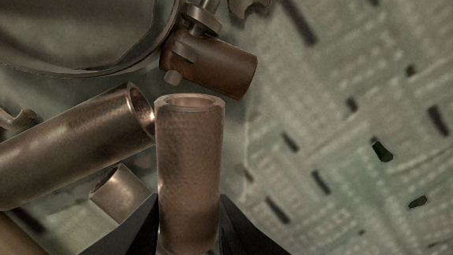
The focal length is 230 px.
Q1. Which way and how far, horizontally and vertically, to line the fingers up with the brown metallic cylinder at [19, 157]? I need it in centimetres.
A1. Translate 8.8 cm left and 1.4 cm up.

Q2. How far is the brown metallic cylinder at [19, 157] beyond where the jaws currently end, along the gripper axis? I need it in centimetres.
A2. I'd say 2.1 cm.

